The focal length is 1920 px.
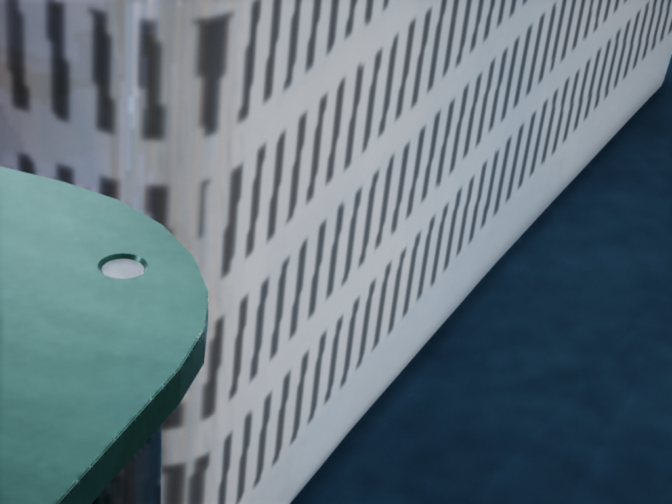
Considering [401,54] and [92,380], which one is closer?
[92,380]

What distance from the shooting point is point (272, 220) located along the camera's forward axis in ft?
2.208

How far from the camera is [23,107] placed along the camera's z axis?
0.619 meters

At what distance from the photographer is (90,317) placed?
0.467 m

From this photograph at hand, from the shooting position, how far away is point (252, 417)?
0.721 meters

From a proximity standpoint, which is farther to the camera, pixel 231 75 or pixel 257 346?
pixel 257 346

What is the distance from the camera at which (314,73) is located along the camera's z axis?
665 mm

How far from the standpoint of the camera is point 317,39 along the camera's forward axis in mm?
657

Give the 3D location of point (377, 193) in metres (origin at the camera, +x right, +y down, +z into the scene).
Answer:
(0.017, -0.023, 0.773)

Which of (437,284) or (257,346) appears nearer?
(257,346)

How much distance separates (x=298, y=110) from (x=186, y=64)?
0.258ft

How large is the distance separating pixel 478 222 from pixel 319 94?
270mm

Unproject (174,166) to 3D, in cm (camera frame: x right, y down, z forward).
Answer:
(-5.2, -2.7, 61.2)

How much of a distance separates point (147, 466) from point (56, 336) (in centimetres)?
6.7

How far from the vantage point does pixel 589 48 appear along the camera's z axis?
1016 mm

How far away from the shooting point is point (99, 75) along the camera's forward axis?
59.8 centimetres

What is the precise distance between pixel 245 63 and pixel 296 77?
0.047 m

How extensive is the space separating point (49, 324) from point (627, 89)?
0.709m

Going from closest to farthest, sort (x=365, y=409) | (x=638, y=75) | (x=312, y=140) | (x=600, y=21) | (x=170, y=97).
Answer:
(x=170, y=97)
(x=312, y=140)
(x=365, y=409)
(x=600, y=21)
(x=638, y=75)

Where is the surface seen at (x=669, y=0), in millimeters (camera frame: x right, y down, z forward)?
(198, -150, 1142)

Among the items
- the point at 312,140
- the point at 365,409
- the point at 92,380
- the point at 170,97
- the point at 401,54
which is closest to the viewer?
the point at 92,380

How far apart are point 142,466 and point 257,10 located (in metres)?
0.163

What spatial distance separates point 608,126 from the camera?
3.644 feet
